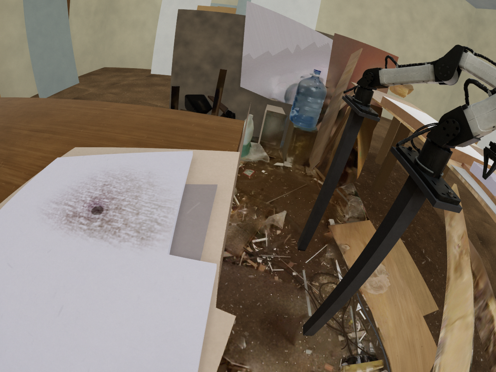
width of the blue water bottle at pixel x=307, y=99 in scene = 0.20 m.
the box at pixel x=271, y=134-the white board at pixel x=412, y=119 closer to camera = The white board.
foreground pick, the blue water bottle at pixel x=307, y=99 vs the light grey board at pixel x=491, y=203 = The light grey board.
